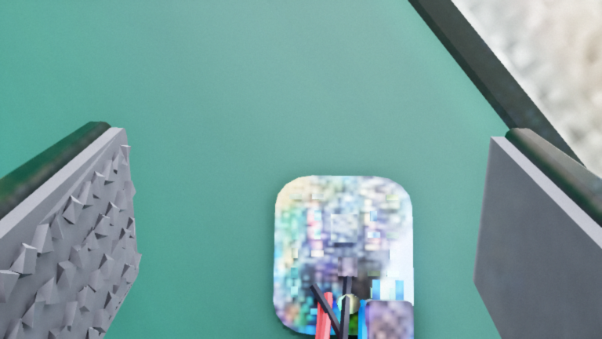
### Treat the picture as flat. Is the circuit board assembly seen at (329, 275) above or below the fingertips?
below

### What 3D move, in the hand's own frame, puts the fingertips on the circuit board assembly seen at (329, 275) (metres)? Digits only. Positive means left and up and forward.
-0.006, -0.043, 0.053

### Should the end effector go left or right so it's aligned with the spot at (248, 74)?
left

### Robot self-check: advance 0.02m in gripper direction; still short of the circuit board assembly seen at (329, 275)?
yes

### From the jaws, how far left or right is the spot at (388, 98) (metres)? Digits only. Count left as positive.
-0.022

